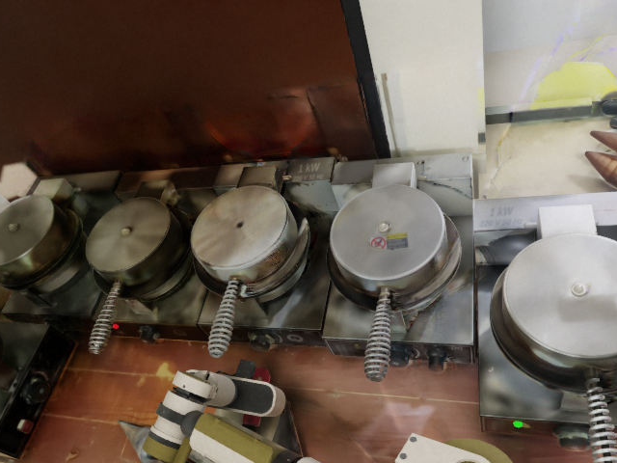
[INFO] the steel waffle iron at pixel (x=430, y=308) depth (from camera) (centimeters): 87.4
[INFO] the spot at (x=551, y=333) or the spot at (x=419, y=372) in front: spot at (x=551, y=333)
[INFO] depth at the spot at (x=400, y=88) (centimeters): 89.0
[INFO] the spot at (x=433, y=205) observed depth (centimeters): 79.1
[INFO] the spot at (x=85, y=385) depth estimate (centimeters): 110.2
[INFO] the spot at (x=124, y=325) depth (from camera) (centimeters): 106.8
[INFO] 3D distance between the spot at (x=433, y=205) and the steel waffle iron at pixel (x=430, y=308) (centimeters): 18.7
